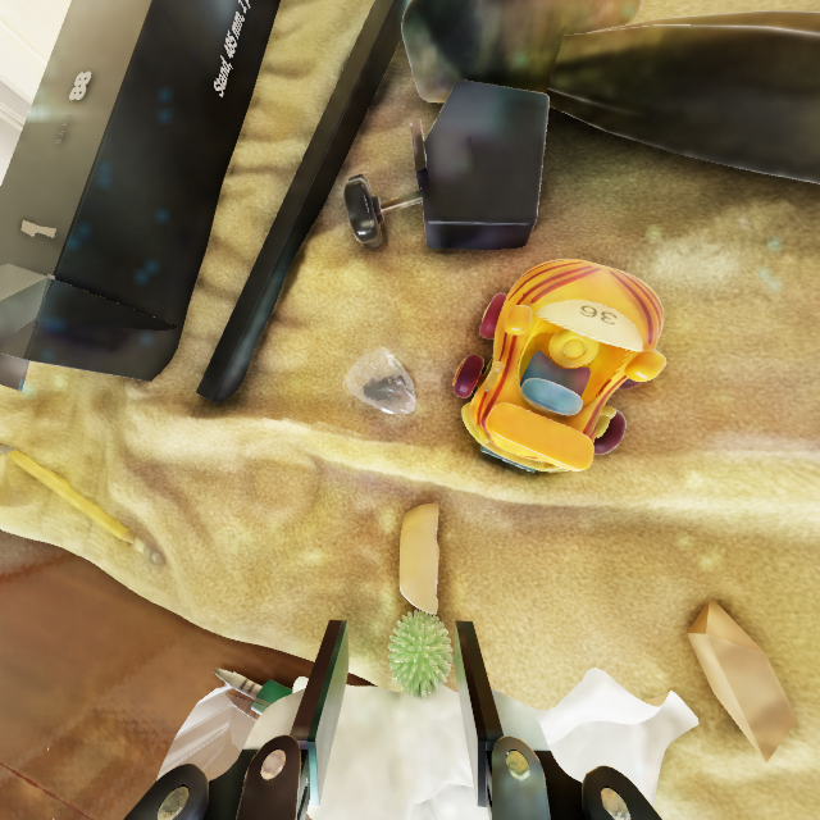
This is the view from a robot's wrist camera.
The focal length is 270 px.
how far ahead along the gripper direction is the curved tan strip near [419, 583]
Answer:
5.0 centimeters
How far in the gripper's pointing direction does the long black bar near [276, 251] lie beyond the fingertips?
Answer:
9.6 centimeters
what's the forward distance to the yellow pencil near [101, 519] from the fingertips along the gripper's axis
Answer:
10.1 centimeters
